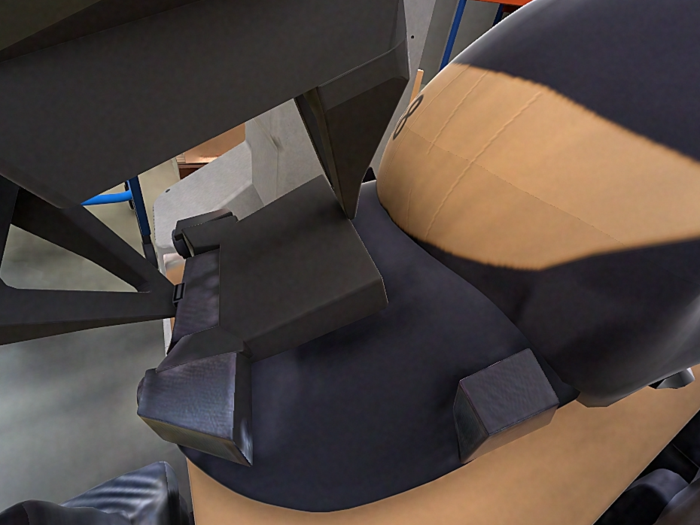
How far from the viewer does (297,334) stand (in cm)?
10.9

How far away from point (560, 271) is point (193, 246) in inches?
5.82

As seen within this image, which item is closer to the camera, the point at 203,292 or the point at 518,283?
the point at 518,283

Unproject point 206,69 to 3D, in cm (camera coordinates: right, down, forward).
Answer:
(-2.2, -3.0, 5.1)

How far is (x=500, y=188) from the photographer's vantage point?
0.10 metres

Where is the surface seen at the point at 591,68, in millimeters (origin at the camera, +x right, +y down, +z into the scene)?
(72, -57, 92)

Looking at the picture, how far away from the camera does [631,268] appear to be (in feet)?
0.28

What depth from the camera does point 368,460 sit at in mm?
105

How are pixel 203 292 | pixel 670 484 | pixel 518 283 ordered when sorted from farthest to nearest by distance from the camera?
pixel 670 484 > pixel 203 292 > pixel 518 283

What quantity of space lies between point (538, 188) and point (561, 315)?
40 mm

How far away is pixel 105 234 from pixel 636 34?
0.595ft

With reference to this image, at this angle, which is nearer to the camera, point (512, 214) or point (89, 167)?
point (89, 167)

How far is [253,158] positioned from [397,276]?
0.47 metres

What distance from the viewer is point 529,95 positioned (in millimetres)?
97

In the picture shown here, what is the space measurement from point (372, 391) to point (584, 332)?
0.07 meters

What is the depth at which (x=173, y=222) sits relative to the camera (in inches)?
24.67

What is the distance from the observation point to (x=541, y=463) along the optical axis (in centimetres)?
14.3

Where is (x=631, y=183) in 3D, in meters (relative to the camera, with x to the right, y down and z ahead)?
(0.076, -0.021, 0.084)

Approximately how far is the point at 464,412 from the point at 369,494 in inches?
1.69

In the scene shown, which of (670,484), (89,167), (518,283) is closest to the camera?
(89,167)

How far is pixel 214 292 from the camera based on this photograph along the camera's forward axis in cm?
13.2

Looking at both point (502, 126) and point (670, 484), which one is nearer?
point (502, 126)

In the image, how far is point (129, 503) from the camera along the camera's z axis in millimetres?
315
